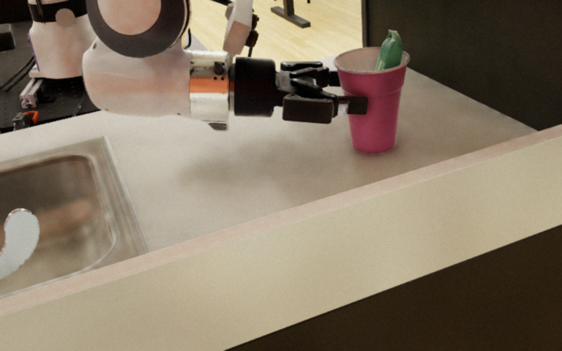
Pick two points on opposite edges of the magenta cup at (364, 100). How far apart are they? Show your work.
Physical size ~ 13.6 cm
Edges: (356, 150), (374, 46)
Apparent size = sqrt((374 - 356)**2 + (150 - 46)**2) = 106 px
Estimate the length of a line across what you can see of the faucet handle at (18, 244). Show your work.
Physical size ~ 2.6 cm
Edges: (4, 242), (35, 247)
Apparent size = sqrt((35 - 4)**2 + (247 - 242)**2) = 31 px
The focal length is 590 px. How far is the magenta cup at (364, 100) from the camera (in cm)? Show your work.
Distance = focal length * physical size / apparent size = 590 * 13.6 / 106 = 75.7 cm
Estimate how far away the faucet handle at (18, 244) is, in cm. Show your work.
Distance = focal length * physical size / apparent size = 590 * 2.6 / 31 = 49.5 cm
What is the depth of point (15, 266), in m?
0.528
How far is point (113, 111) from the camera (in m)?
0.731
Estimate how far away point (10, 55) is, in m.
1.370
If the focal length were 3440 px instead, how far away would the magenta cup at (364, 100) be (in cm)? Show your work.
Distance = focal length * physical size / apparent size = 3440 * 13.6 / 106 = 441.4 cm
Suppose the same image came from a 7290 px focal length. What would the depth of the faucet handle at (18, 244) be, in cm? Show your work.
Distance = focal length * physical size / apparent size = 7290 * 2.6 / 31 = 611.4 cm
